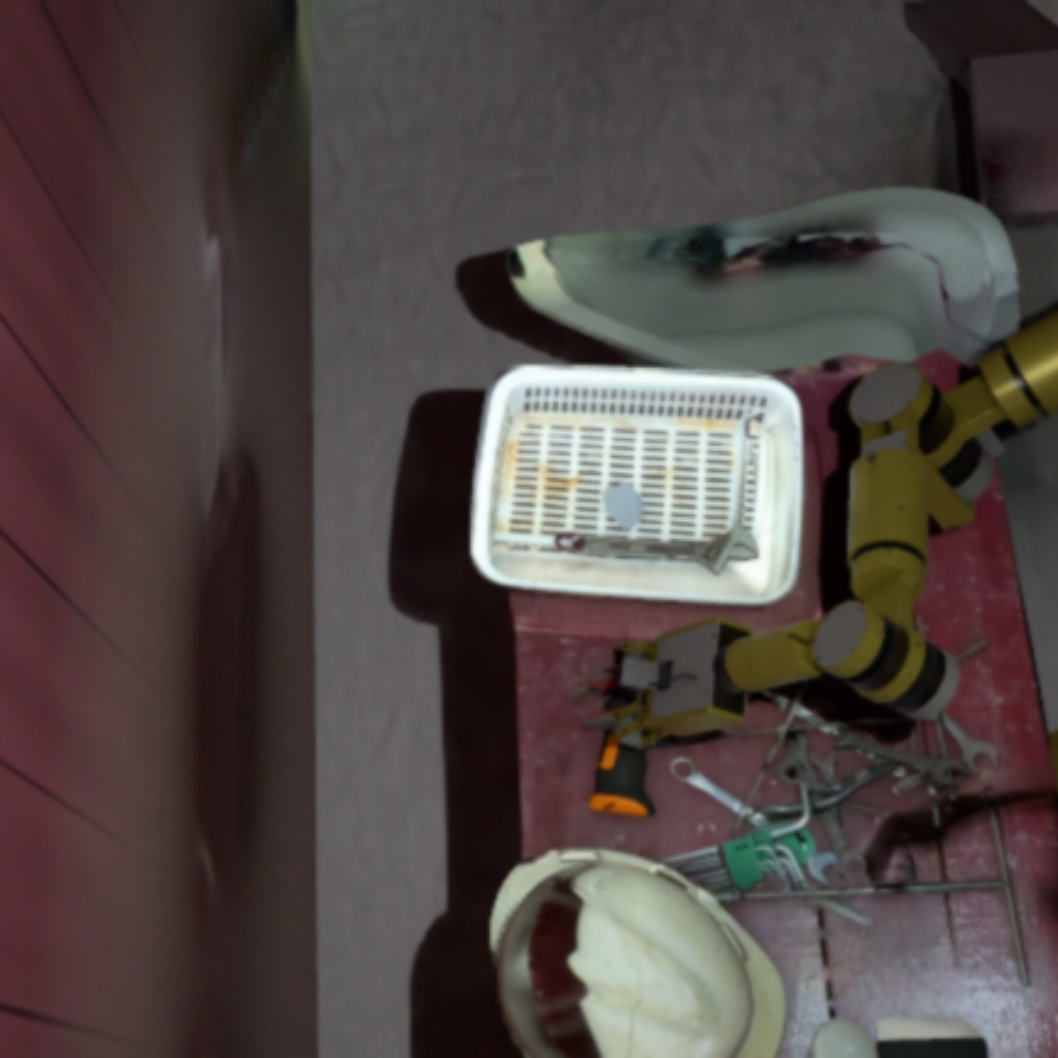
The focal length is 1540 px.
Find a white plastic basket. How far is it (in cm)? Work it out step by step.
Pixel: (674, 444)
Edges: (475, 475), (802, 493)
Span in the image = √((802 − 475)² + (493 − 475)²) = 327 px
Real span ≈ 33.4 cm
Distance from the camera = focal length × real span / span in the image = 1540 × 33.4 / 327 = 157.3 cm
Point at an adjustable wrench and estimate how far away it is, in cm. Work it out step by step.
Pixel: (699, 552)
Edges: (583, 554), (758, 551)
Span in the image = √((758 − 583)² + (554 − 551)²) = 175 px
Real span ≈ 18.3 cm
Distance from the camera = focal length × real span / span in the image = 1540 × 18.3 / 175 = 161.0 cm
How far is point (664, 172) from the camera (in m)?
3.003
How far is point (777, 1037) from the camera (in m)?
1.441
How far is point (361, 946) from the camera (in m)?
2.535
